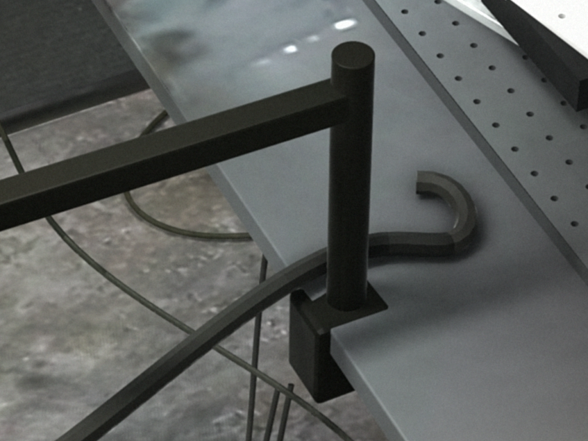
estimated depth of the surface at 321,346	1.65 m
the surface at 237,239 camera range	3.00 m
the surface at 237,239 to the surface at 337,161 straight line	1.43 m
